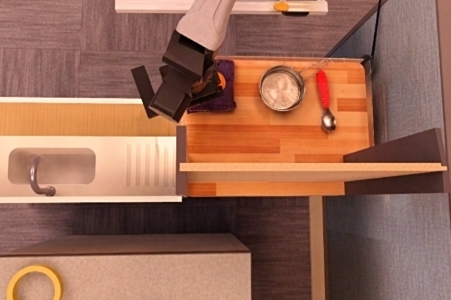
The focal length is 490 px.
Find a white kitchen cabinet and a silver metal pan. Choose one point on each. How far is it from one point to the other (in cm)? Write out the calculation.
White kitchen cabinet: at (75, 100), depth ≈ 111.3 cm
Silver metal pan: at (279, 90), depth ≈ 103.8 cm
Offset across the image ≈ 46.0 cm
Depth offset = 111.3 - 103.8 = 7.5 cm
Total distance = √(offset across the image² + depth offset²) = √(46.0² + 7.5²) = 46.6 cm
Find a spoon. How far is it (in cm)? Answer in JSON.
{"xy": [329, 120], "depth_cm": 103.9}
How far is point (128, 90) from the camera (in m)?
1.55
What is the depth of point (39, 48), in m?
1.54
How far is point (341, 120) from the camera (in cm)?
104.4
